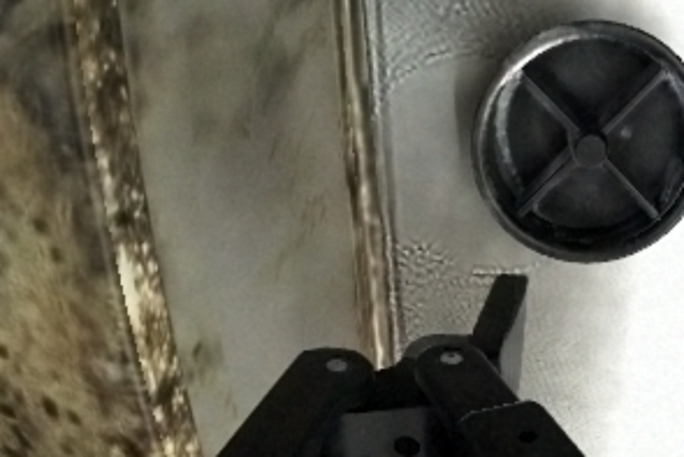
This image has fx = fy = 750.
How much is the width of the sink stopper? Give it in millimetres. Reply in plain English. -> Width-wise, the sink stopper comes in at 84 mm.
